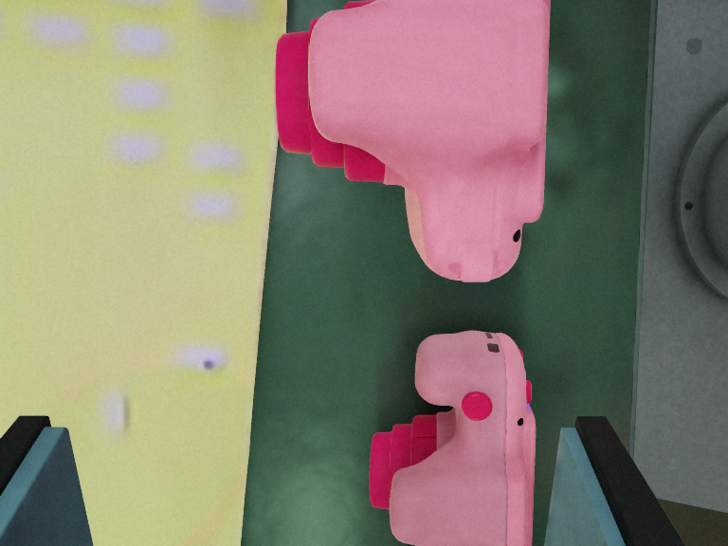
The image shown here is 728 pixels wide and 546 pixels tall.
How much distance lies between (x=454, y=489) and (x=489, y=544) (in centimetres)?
1.7

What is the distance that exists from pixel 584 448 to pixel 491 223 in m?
0.044

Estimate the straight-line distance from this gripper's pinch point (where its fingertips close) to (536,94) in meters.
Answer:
0.070

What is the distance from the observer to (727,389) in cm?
59.8

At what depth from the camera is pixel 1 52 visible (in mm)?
223

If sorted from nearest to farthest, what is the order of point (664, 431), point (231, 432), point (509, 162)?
point (509, 162)
point (231, 432)
point (664, 431)

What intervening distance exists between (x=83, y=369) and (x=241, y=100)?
0.342 ft

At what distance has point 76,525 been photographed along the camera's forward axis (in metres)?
0.105

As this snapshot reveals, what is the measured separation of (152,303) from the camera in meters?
0.241

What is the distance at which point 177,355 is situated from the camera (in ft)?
0.801

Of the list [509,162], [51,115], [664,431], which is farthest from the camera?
[664,431]

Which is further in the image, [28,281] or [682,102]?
[682,102]

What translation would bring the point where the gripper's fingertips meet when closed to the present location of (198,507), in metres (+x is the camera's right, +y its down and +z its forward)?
(-0.050, 0.048, 0.144)

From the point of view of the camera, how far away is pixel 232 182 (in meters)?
0.235

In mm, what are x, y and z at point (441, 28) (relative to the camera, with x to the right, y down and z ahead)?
(12, -37, 110)

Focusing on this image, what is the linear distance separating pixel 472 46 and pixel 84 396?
191mm

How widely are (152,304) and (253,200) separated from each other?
0.049 m

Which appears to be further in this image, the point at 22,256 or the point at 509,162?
the point at 22,256

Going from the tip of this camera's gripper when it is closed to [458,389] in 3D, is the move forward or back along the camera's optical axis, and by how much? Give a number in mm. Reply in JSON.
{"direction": "forward", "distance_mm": 94}

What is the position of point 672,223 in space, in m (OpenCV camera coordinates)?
(0.246, -0.040, 0.577)

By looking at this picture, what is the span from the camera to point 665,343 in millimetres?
592

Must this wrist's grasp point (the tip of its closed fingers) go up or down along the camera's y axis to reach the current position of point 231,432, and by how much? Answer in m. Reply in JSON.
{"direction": "down", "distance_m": 0.021}

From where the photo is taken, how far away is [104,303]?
24.1cm

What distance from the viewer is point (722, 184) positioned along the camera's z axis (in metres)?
0.532

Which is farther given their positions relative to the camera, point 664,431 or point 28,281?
point 664,431

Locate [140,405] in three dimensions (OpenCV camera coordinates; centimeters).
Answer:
(-7.6, 4.5, 24.7)

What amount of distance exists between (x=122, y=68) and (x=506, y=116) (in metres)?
0.154
